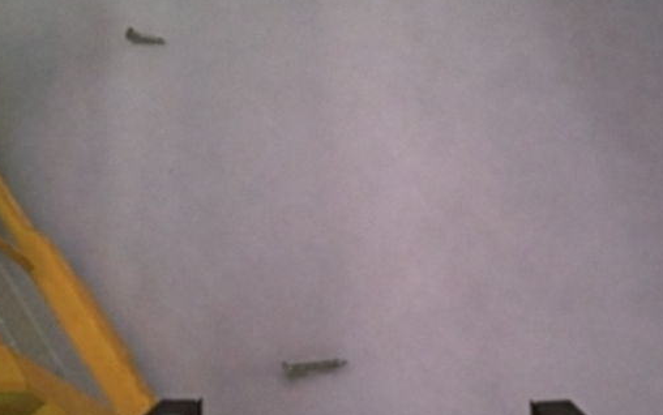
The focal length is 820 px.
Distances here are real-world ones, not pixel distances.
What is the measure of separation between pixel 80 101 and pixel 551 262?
0.885ft

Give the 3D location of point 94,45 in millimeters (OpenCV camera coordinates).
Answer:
(-134, -92, 471)

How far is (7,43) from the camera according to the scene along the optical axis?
49.6 cm

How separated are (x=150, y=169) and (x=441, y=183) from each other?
0.147 meters

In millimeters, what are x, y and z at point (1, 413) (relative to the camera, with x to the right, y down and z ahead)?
(-80, 50, 206)

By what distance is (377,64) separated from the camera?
15.67 inches

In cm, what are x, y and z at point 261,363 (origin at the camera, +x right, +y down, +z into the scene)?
(-2.8, 6.3, 33.3)

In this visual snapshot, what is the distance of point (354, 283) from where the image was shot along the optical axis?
338mm

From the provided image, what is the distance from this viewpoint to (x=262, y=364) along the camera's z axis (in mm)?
332

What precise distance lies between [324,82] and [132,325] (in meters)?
0.145

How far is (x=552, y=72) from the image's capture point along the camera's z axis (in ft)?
1.193

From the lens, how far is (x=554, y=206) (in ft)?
1.077

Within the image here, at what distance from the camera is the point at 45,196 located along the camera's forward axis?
41.9 centimetres

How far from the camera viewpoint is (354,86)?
39.5 centimetres

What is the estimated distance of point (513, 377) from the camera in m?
0.297

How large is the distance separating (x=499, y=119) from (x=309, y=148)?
0.088 meters
